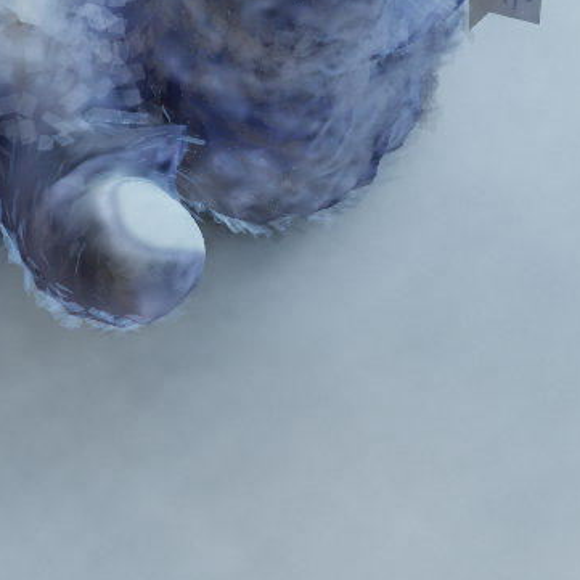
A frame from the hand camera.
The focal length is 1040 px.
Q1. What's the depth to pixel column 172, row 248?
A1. 23.8 cm

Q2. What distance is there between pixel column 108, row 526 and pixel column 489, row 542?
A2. 12.4 cm

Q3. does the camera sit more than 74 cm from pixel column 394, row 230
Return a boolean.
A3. false

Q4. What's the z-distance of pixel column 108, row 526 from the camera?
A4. 34.1 cm

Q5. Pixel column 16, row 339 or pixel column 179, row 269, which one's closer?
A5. pixel column 179, row 269

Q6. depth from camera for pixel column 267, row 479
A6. 34.1 cm

